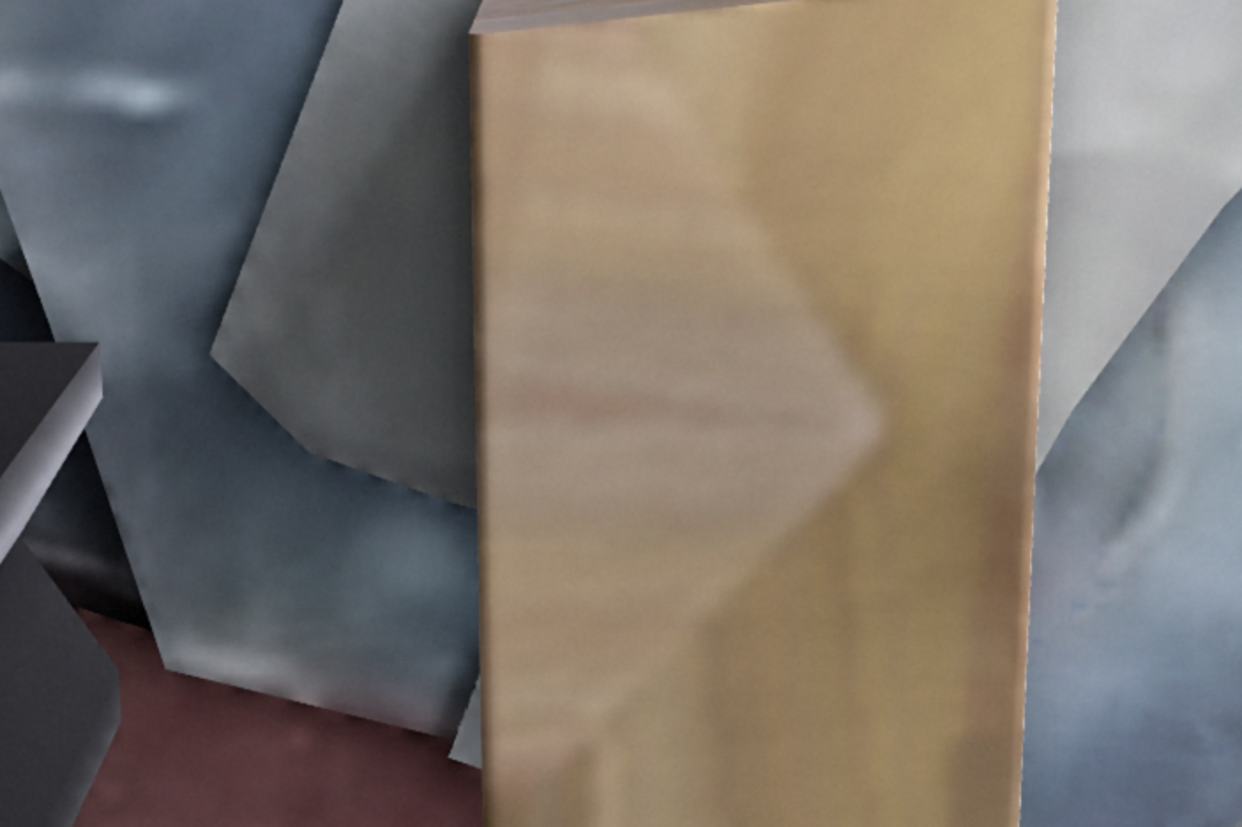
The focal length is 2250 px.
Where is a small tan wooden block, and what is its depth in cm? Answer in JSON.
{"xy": [875, 136], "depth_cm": 11.5}
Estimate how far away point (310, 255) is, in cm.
14.8
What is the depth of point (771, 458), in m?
0.120
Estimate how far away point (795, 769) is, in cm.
12.4
